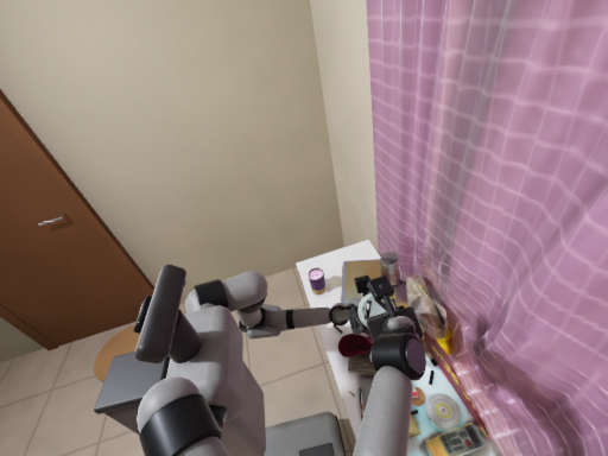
Query: how far apart the yellow handheld electronics at (456, 442) and the box at (445, 341)
A rough figure will do. Say it as you would aloud.
Result: twenty-five centimetres
Query: Which one is closer to the lens, the yellow handheld electronics at (456, 442) or pixel (169, 400), in this image?
Result: pixel (169, 400)
Query: Is the camera closer to the round light at (442, 417) than to pixel (77, 185)? True or false?
Result: true
Query: How far from the camera would you say pixel (502, 450) is? A rough figure will do. Say it as you would aloud.
Result: sixty-nine centimetres
Query: Compute the norm of the vector from the round light at (442, 417) to the zip pouch at (429, 317). A rough figure will do. Say it as you would aloud.
Result: twenty-seven centimetres
Query: Which of these is closer to the viewer: pixel (64, 112) or the zip pouch at (429, 317)?
Result: the zip pouch at (429, 317)
